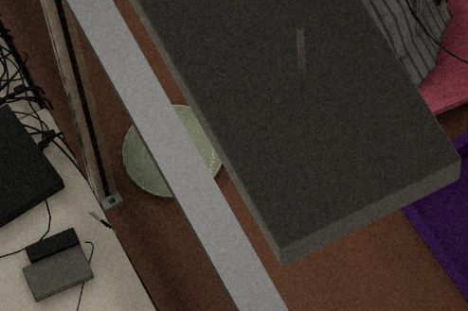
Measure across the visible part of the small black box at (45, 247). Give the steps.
Real size ≈ 10.0 cm
Opposite edges: (27, 255), (76, 235)
Apparent size = √((76 − 27)² + (255 − 235)²) = 53 px
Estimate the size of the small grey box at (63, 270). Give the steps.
Real size ≈ 12.1 cm
Opposite edges: (28, 285), (88, 260)
Apparent size = √((88 − 28)² + (285 − 260)²) = 65 px
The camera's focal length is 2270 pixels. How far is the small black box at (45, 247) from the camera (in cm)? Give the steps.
Distance from the camera = focal length × real size ÷ apparent size = 2270 × 10.0 ÷ 53 = 428.3 cm
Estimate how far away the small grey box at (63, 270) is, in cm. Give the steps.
Distance from the camera = focal length × real size ÷ apparent size = 2270 × 12.1 ÷ 65 = 422.6 cm
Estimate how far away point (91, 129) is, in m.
4.11
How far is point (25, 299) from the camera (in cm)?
429.6
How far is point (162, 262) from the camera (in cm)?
431.5
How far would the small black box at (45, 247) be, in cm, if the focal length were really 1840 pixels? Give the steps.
Distance from the camera = focal length × real size ÷ apparent size = 1840 × 10.0 ÷ 53 = 347.2 cm
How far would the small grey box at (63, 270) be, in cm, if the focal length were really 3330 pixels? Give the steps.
Distance from the camera = focal length × real size ÷ apparent size = 3330 × 12.1 ÷ 65 = 619.9 cm
